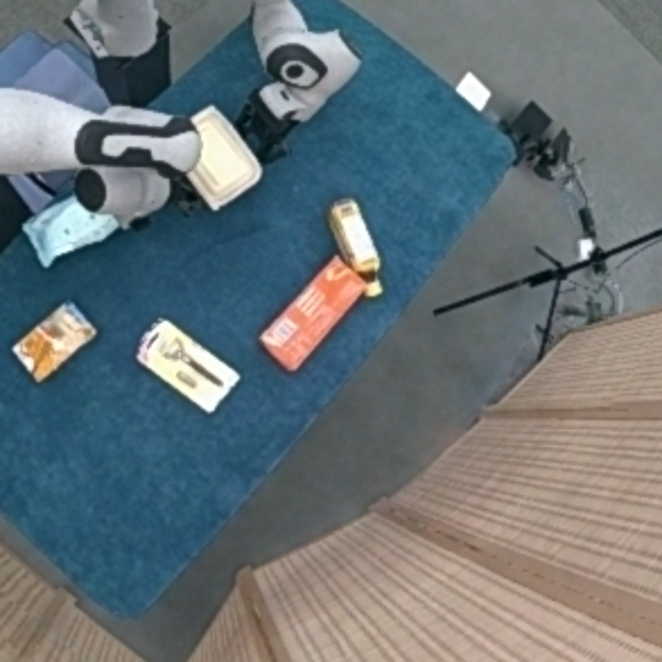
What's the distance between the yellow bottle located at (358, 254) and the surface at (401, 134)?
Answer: Around 0.344 m.
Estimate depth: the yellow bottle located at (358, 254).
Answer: Around 1.187 m.
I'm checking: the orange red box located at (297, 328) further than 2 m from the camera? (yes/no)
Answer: No.
